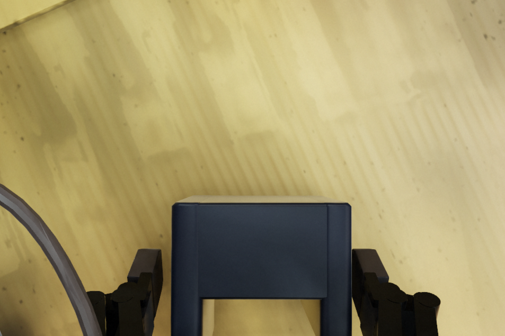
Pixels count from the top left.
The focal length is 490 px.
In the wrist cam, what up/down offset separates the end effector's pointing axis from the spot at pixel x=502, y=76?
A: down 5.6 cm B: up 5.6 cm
B: up 5.6 cm
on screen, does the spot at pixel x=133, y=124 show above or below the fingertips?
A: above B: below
A: above
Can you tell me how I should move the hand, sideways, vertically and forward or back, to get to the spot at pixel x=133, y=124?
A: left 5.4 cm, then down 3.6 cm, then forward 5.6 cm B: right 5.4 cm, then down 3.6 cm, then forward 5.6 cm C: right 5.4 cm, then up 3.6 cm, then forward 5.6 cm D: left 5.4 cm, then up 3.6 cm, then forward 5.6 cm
D: left 5.4 cm, then up 3.6 cm, then forward 5.6 cm
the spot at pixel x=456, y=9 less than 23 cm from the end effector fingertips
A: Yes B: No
A: Yes
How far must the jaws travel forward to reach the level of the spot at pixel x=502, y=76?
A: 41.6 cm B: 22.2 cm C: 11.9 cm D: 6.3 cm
D: 6.3 cm
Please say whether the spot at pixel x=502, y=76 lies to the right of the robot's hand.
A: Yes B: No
A: Yes
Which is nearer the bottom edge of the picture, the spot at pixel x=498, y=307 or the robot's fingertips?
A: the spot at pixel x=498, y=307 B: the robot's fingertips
A: the spot at pixel x=498, y=307
